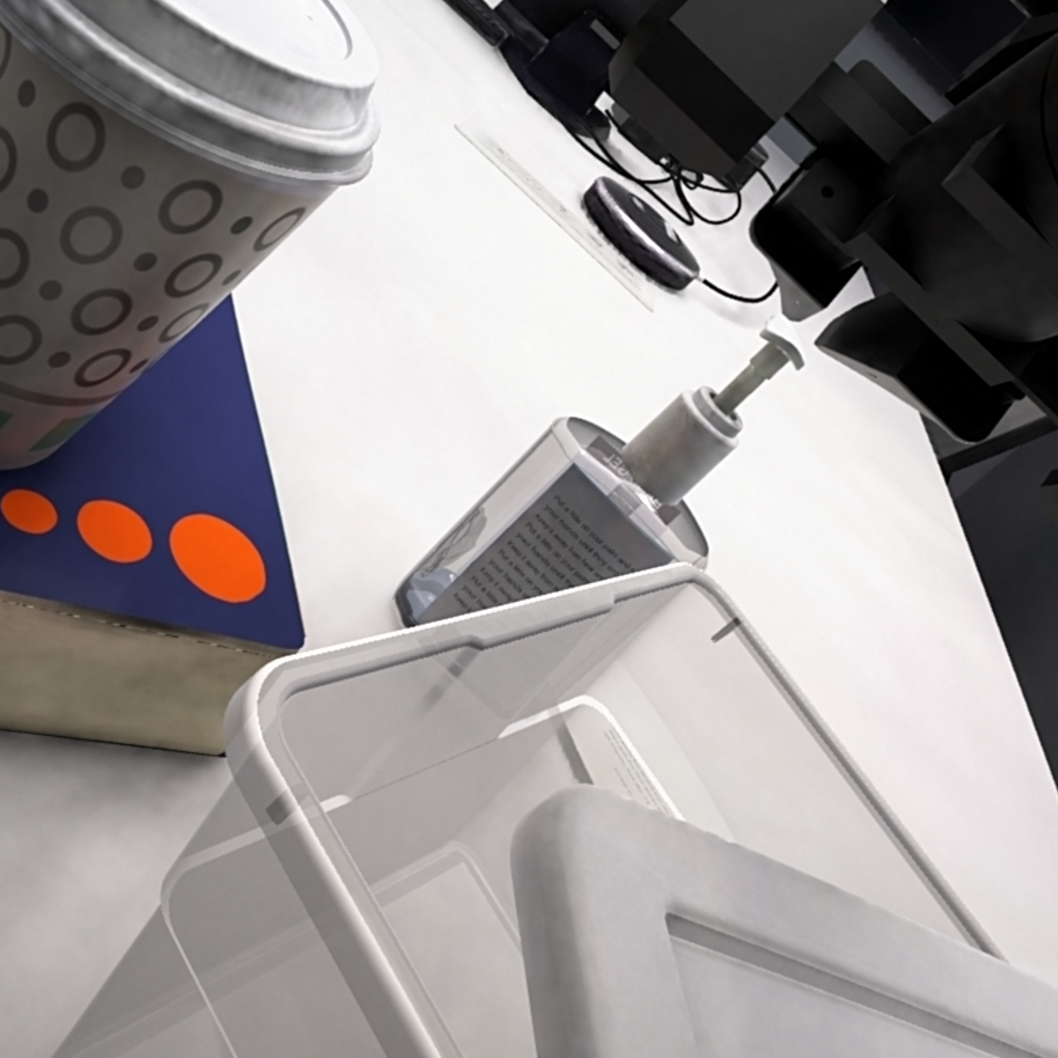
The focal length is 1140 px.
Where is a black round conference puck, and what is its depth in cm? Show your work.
Pixel: (658, 252)
Endpoints: (591, 184), (689, 283)
Size in the image = sqrt((689 - 591)^2 + (283 - 184)^2) = 139 px
Physical size: about 13.4 cm
Distance from the camera = focal length * physical size / size in the image = 1140 * 13.4 / 139 = 109.9 cm
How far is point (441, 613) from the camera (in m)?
0.41
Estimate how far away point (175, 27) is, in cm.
20.4
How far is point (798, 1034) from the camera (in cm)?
20.5
